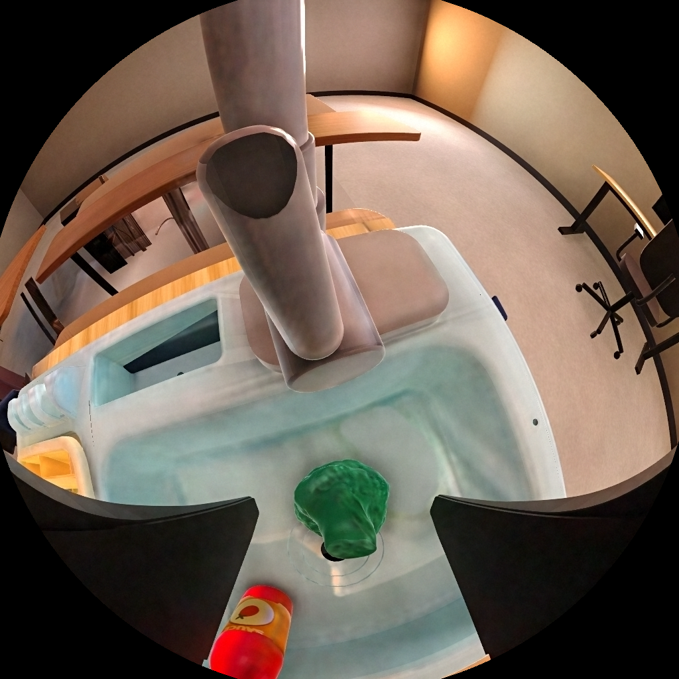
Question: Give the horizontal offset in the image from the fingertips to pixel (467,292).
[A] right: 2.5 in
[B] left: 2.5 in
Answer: A

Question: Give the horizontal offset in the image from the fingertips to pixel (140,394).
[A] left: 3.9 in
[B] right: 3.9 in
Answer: A

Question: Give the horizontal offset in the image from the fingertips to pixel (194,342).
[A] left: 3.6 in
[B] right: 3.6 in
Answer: A

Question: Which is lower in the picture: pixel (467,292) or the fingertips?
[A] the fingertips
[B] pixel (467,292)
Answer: A

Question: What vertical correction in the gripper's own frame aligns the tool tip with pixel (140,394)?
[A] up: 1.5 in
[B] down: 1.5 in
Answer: A

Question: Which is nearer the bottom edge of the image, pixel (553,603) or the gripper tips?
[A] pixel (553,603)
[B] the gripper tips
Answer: A

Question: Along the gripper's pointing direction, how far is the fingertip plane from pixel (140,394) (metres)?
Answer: 0.017 m

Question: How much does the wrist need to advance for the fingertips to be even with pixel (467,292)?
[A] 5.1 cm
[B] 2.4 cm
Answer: A

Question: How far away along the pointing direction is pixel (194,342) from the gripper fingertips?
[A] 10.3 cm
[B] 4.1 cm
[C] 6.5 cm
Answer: C

